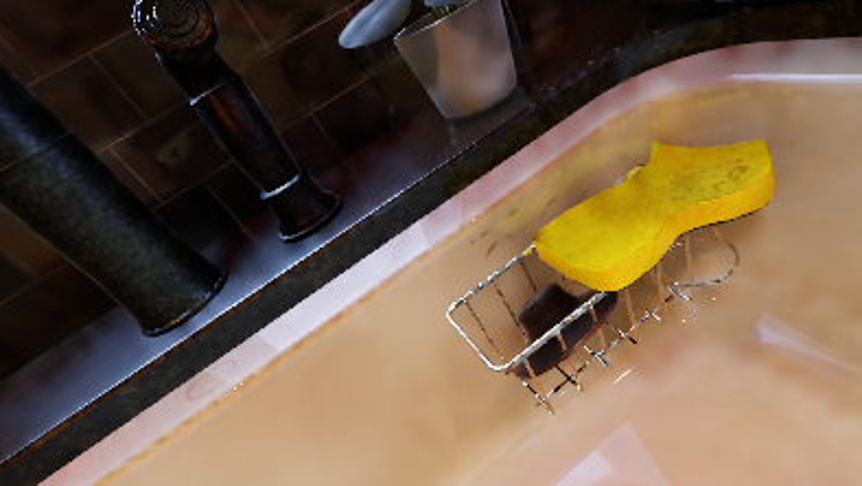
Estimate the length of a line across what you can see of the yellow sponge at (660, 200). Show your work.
True size ≈ 13.5 cm
Edges: (551, 265), (763, 141)
Apparent size = √((763 - 551)² + (265 - 141)²) = 246 px
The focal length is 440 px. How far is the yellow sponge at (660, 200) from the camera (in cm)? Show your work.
Depth = focal length × true size / apparent size = 440 × 13.5 / 246 = 24.1 cm
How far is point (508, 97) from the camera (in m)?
0.31
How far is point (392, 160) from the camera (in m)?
0.32
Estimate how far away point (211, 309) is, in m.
0.26
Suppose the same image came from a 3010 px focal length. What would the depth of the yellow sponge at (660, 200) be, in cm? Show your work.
Depth = focal length × true size / apparent size = 3010 × 13.5 / 246 = 165.2 cm
